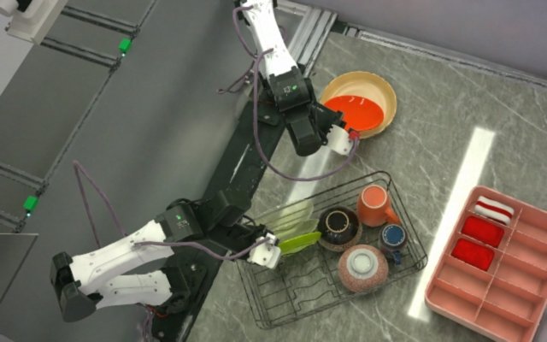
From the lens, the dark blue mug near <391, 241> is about one hundred thirty-nine centimetres away.
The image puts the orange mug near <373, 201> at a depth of one hundred forty-one centimetres.
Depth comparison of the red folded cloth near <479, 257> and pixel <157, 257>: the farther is the red folded cloth near <479, 257>.
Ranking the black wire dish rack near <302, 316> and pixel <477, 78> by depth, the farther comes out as pixel <477, 78>.
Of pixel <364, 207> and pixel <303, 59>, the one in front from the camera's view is pixel <364, 207>.
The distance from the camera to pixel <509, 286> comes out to one hundred thirty-seven centimetres.
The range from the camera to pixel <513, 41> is one hundred fifty-six centimetres.
